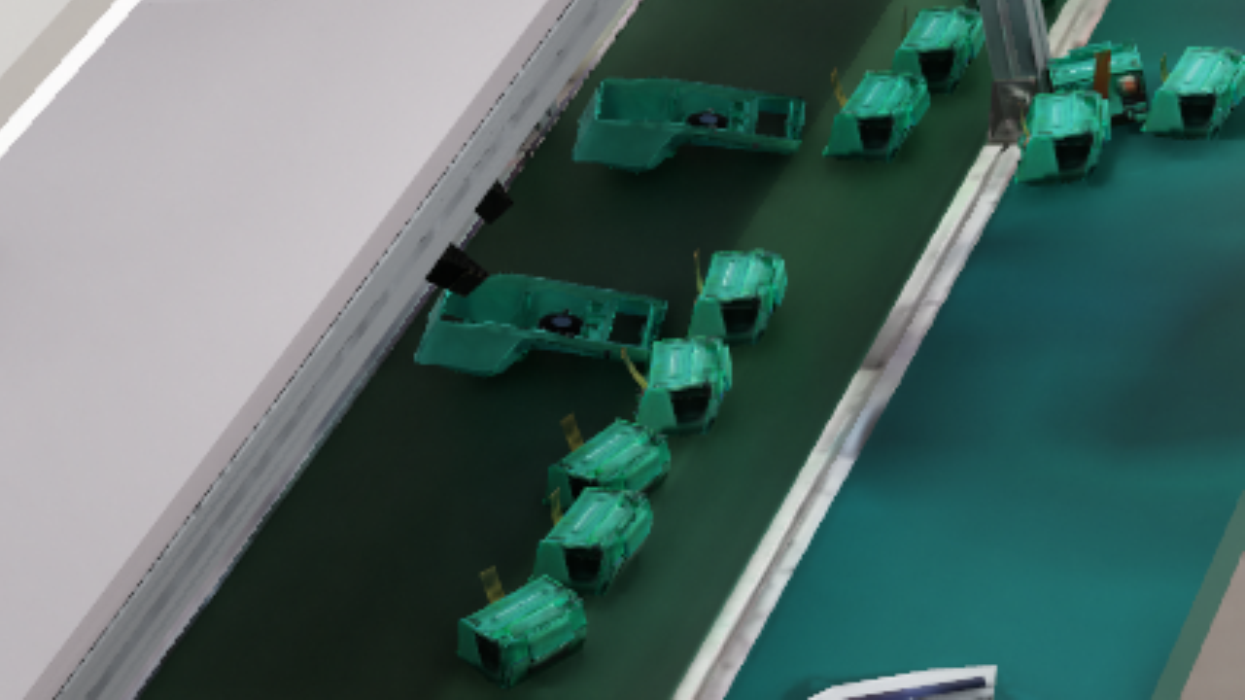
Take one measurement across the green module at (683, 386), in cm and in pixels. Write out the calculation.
Real size ≈ 7.2 cm
Edge pixels: (635, 395), (731, 379)
Apparent size = √((731 - 635)² + (395 - 379)²) = 97 px
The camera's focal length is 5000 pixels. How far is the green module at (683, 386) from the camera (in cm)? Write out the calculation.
Distance from the camera = focal length · real size / apparent size = 5000 · 7.2 / 97 = 371.1 cm
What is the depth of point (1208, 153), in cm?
393.4
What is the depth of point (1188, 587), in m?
3.395
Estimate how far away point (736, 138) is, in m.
4.094
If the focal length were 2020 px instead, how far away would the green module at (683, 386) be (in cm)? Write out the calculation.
Distance from the camera = focal length · real size / apparent size = 2020 · 7.2 / 97 = 149.9 cm
